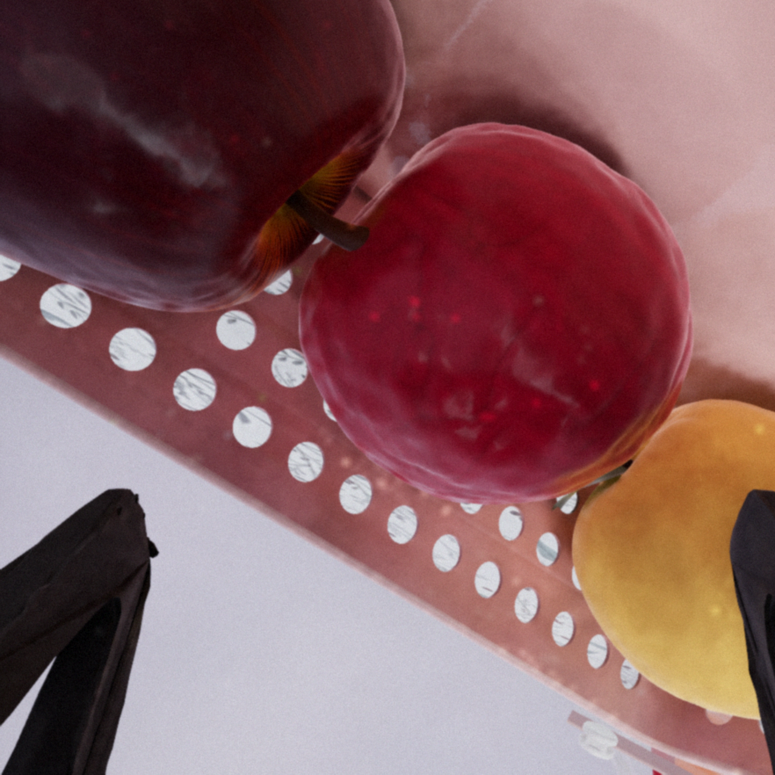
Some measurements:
hey which is nearer the gripper tips, pixel (666, 481) or the red fruit at pixel (521, 268)?
Answer: The red fruit at pixel (521, 268)
